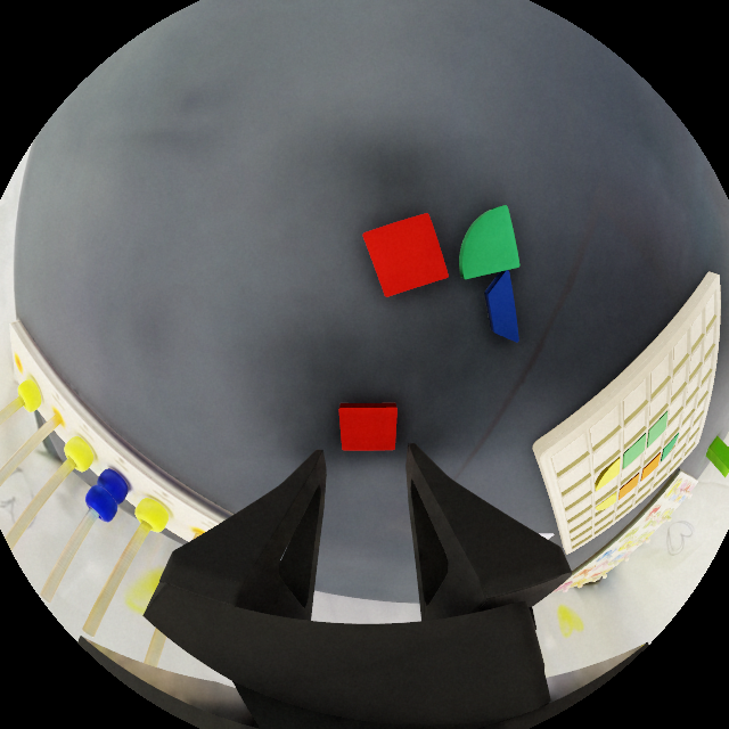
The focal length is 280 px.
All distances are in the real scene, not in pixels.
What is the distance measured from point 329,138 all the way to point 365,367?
0.303ft

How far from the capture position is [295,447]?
132mm

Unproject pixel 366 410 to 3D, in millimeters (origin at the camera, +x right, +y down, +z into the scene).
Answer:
(1, 20, 117)

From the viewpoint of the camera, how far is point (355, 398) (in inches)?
4.71

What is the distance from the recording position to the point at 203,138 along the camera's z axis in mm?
72

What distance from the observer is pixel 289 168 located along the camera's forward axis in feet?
0.27

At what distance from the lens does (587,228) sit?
84 millimetres

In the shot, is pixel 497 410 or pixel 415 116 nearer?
pixel 415 116

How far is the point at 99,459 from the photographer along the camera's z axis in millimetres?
137

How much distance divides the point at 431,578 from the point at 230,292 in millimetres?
130

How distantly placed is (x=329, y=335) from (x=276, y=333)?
0.02 meters

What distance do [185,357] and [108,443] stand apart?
110 millimetres

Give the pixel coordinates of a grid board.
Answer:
(564,465)

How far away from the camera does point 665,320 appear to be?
0.10 metres

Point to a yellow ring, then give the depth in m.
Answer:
(146, 505), 0.138 m

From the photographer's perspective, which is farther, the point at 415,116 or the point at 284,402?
the point at 284,402

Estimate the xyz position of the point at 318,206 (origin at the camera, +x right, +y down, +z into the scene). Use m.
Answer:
(-0.017, -0.057, 0.087)

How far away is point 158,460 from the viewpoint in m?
0.14

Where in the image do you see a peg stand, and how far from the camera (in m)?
(152,478), 0.137 m
